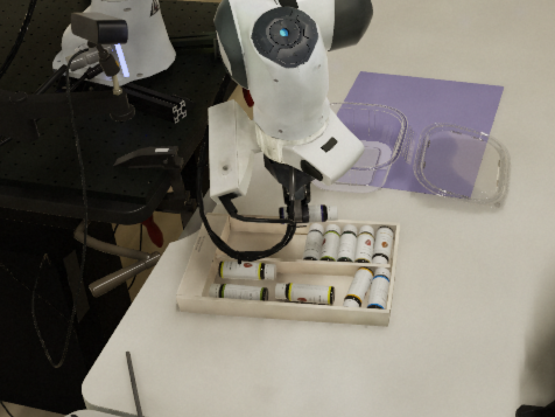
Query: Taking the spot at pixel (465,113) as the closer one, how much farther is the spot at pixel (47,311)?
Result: 0.29 m.
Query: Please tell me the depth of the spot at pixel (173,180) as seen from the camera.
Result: 1.49 m.
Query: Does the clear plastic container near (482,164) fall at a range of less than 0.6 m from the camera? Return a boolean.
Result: False
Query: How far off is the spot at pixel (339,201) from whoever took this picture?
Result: 1.43 m.
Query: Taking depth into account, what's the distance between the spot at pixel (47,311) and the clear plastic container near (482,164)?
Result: 0.92 m.
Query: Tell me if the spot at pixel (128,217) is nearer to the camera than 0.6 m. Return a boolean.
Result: False
